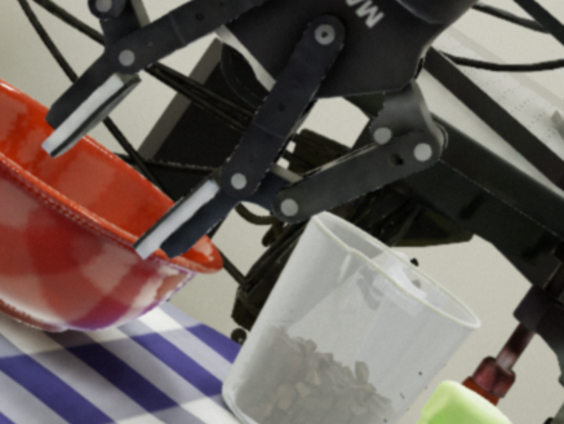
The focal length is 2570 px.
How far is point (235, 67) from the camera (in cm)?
205.7
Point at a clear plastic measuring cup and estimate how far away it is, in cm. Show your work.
Pixel: (355, 345)
Edges: (269, 295), (408, 408)
Span in pixels = √((408 - 269)² + (408 - 295)²) = 179 px
Real span ≈ 7.3 cm
Depth = focal length · real span / span in pixels = 2570 · 7.3 / 179 = 104.8 cm
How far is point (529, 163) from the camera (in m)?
1.265
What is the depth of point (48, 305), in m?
0.953
